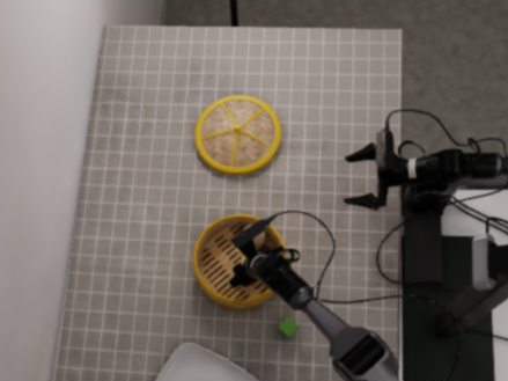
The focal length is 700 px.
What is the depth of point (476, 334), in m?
1.595
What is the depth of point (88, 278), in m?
1.741
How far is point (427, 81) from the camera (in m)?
2.593
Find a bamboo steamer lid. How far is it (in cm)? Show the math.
Location: (248, 134)
Edges: (208, 164), (267, 105)
Span in the image = √((267 - 208)² + (164 - 105)²) = 83 px
Physical span ≈ 22.0 cm
Depth = focal length · physical span / span in the image = 700 · 22.0 / 83 = 185.5 cm
